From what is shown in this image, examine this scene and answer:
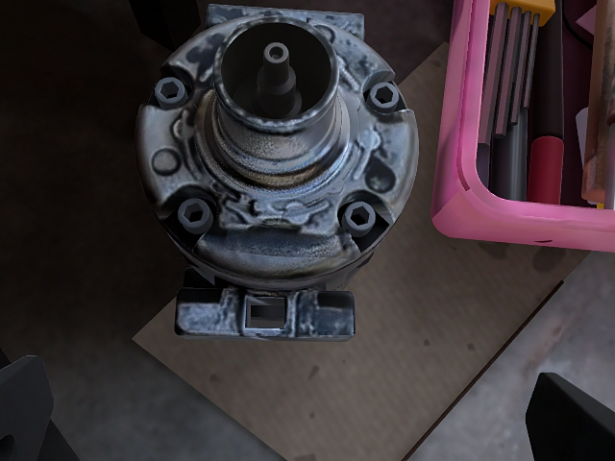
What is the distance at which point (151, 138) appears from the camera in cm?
21.3

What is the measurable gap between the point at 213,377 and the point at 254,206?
19.6cm

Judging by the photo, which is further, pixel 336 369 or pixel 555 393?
pixel 336 369

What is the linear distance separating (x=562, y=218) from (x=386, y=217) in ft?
0.41

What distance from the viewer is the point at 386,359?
1.222 ft

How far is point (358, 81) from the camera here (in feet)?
0.73

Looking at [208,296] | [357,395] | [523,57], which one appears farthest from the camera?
[523,57]

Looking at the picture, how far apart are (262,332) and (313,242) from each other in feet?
0.15

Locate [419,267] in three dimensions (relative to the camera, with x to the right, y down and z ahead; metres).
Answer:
(0.081, 0.027, 0.390)

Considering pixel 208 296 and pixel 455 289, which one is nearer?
pixel 208 296

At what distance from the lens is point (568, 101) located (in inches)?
16.79

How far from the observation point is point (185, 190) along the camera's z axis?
0.21 m

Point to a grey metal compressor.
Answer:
(290, 127)

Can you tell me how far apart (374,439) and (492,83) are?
0.26 m

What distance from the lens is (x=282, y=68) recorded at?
0.17 metres

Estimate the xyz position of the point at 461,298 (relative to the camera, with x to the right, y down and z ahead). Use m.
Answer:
(0.111, 0.049, 0.387)

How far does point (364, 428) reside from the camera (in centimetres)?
36.0

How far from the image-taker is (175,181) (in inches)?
8.21
